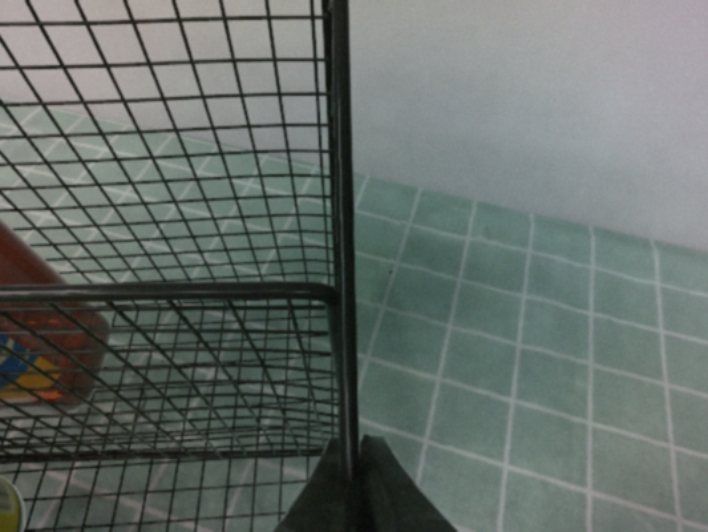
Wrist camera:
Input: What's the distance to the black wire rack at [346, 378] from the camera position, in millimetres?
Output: I'd estimate 88 millimetres.
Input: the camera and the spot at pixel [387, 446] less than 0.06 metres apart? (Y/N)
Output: N.
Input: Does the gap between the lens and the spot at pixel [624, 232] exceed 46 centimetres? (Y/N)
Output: N.
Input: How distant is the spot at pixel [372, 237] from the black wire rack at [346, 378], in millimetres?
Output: About 257 millimetres.
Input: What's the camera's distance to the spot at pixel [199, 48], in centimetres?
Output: That's 32.2 centimetres.
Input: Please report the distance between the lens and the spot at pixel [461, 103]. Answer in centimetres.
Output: The camera is 29.3 centimetres from the spot at pixel [461, 103].
